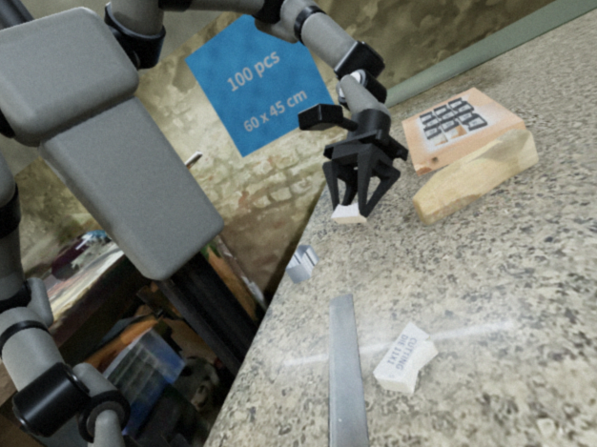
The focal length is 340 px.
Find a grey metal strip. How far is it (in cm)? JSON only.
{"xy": [348, 442], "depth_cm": 22.4}
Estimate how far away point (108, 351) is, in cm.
133.8
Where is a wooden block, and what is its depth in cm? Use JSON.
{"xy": [485, 162], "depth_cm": 36.4}
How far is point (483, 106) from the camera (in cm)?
54.4
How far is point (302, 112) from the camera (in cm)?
42.1
